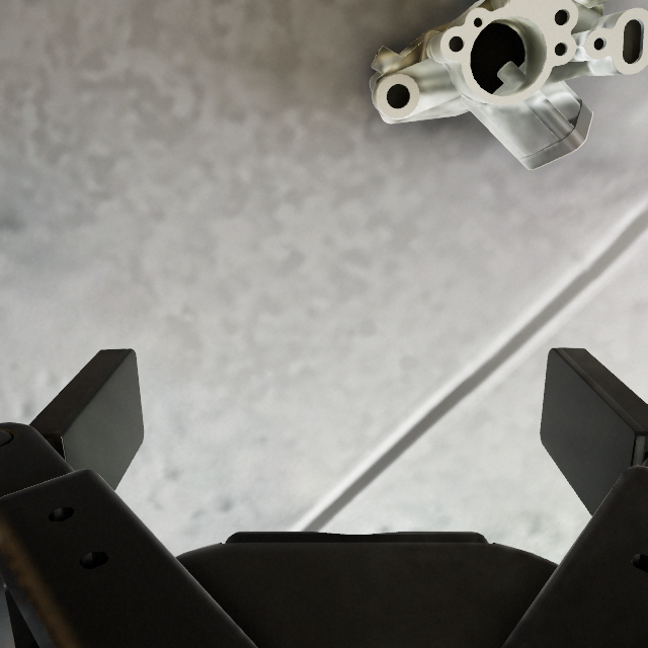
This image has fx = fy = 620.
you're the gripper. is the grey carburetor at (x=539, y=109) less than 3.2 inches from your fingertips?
No
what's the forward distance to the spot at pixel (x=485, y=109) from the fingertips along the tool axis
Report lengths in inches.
4.2 inches
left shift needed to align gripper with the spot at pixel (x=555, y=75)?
No
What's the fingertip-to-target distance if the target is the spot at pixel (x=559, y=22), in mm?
132 millimetres
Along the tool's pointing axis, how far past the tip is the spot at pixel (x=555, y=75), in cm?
9.7 centimetres
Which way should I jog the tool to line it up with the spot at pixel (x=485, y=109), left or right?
Right
